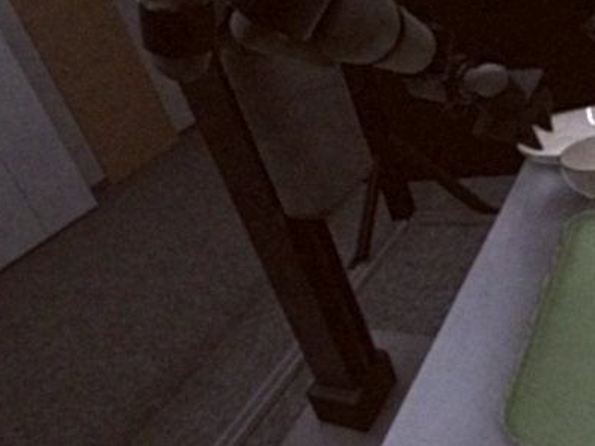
Question: Tell me the distance from the viewpoint to the surface at (x=164, y=348). Report lengths in centimetres.
Answer: 200 cm

Question: Determine whether the surface at (x=222, y=291) is located at a distance greater than 100 cm from the camera.
Answer: yes

Question: Looking at this photo, is the surface at (x=186, y=418) or the surface at (x=276, y=42) farther from where the picture was taken?
Answer: the surface at (x=186, y=418)

Question: Compute the depth of the surface at (x=405, y=235) in camera coordinates. Report lengths in centimetres.
Answer: 209 cm

Question: What distance separates the surface at (x=223, y=317) from the camera? Report lengths in centimetres.
Answer: 205 cm

Question: How much distance separates the camera from the surface at (x=184, y=273)? Report lengths in centimetres.
Answer: 252 cm

